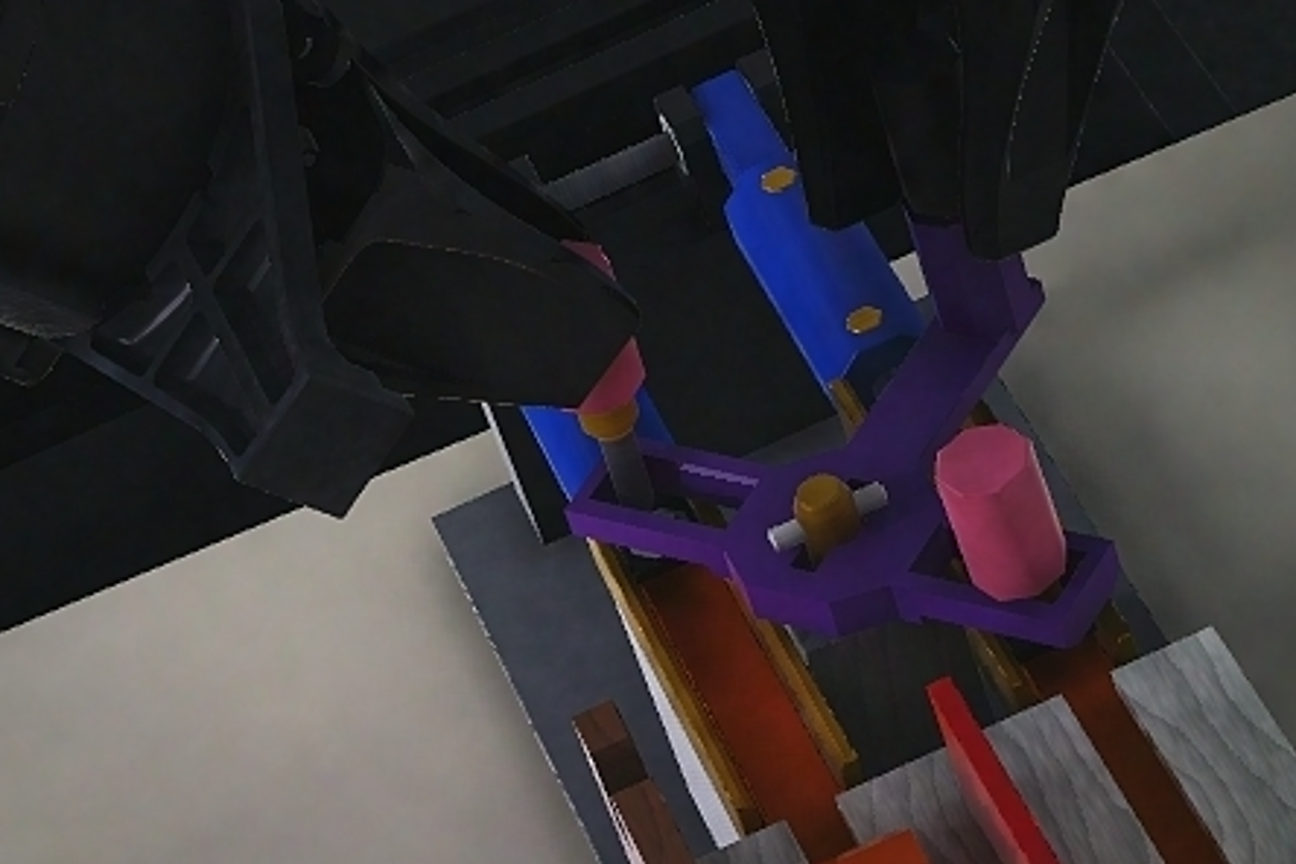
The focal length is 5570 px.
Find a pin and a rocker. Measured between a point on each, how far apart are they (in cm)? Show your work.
Pin: pixel (988, 529), depth: about 87.0 cm
Rocker: pixel (850, 579), depth: about 89.6 cm
Difference across the image: about 2.1 cm
Depth difference = 89.6 - 87.0 = 2.6 cm
Total distance = sqrt(difference across the image^2 + depth difference^2) = sqrt(2.1^2 + 2.6^2) = 3.3 cm
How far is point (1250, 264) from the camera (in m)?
1.066
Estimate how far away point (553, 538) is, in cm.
105.2
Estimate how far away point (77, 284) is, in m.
0.838
